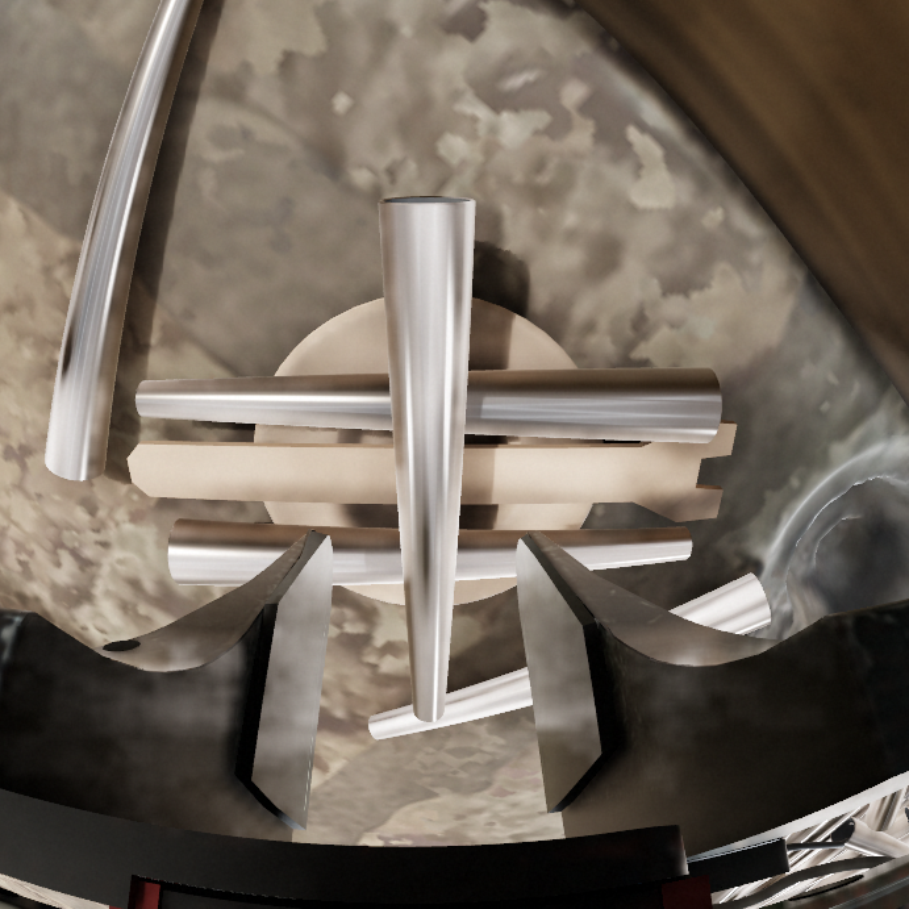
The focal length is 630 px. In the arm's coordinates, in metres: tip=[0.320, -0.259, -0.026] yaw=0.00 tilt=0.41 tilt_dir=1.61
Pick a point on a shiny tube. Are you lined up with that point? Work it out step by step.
Shiny tube: at (433, 463)
Where the gripper would land: (421, 508)
Gap right in the picture ≈ 0.003 m
Gap up in the picture ≈ 0.013 m
Picture right, in the arm's axes = (cos(yaw), sin(yaw)) = (cos(0.00), sin(0.00)) = (1.000, 0.000)
Picture up, in the arm's axes = (-sin(yaw), cos(yaw)) = (0.000, 1.000)
Move = gap right × picture right + gap up × picture up = 0.003 × (1.000, 0.000) + 0.013 × (0.000, 1.000) = (0.003, 0.013) m
Goal = tip + move = (0.320, -0.259) + (0.003, 0.013) = (0.323, -0.246) m
Length of the move = √(0.003² + 0.013²) = 0.013 m
Lined up (within 0.02 m)? 0.013 < 0.02, so yes
